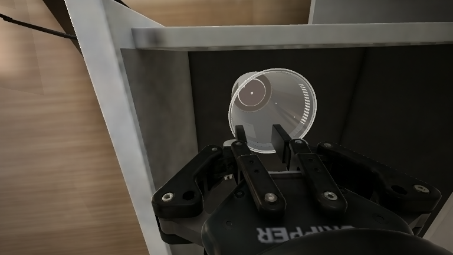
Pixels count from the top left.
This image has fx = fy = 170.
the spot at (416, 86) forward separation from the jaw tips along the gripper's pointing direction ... 9.5 cm
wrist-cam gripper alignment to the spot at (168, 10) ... Left: 16.4 cm; up: 16.5 cm
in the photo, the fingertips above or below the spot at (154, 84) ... Below
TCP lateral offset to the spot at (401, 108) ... Right: 24.7 cm
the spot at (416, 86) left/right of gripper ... Right
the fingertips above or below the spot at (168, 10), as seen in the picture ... Below
